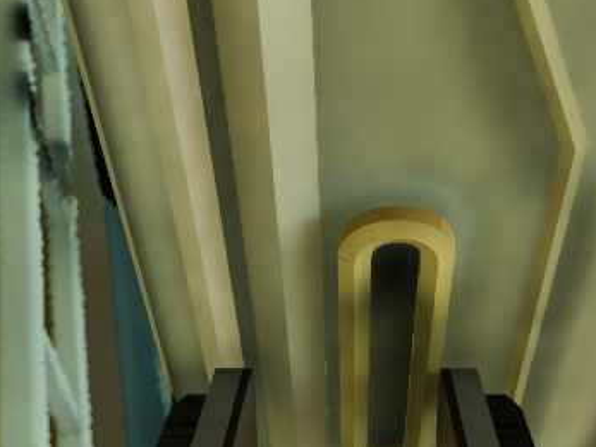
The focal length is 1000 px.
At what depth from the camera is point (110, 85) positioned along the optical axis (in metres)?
0.138

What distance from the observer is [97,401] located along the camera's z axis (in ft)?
0.579

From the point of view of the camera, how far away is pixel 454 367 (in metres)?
0.188

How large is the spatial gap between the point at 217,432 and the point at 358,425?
4.2cm

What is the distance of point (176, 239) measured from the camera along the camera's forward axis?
6.37 inches

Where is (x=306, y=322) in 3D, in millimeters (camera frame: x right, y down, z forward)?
(1, 17, 173)

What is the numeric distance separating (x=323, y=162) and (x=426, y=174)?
0.61 inches

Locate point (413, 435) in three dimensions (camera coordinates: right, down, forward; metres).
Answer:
(0.023, 0.042, 0.196)

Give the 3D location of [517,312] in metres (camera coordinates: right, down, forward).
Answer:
(0.039, 0.016, 0.174)

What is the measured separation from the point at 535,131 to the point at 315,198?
34 mm

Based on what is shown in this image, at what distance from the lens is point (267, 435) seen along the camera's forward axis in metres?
0.209

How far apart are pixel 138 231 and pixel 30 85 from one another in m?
0.044

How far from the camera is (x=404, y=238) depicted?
5.88 inches

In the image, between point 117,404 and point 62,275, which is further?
point 117,404

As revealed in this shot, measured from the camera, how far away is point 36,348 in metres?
0.165

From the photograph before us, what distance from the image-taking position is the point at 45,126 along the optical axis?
4.95 inches

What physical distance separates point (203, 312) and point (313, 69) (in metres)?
0.058

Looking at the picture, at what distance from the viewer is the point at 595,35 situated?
0.128m

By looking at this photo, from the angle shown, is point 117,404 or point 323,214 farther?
point 117,404

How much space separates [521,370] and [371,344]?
0.096 feet
